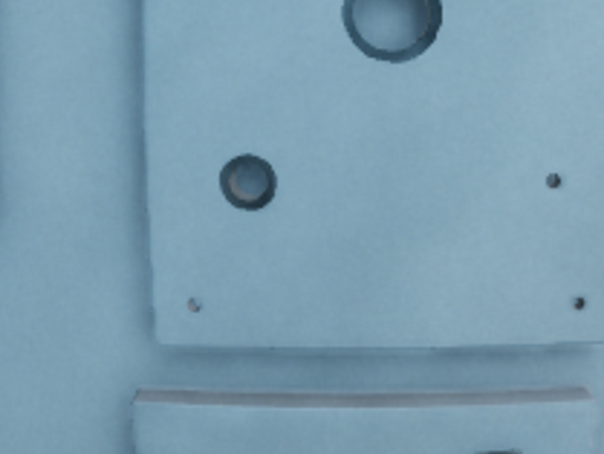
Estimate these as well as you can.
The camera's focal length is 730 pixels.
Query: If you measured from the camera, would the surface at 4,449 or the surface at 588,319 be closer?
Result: the surface at 588,319
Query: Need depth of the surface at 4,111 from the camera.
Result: 6.7in
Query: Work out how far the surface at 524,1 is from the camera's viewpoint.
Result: 5.9in
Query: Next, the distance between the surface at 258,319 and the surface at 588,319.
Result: 3.1in
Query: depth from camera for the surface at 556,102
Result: 6.1in
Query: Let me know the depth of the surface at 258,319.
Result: 6.6in
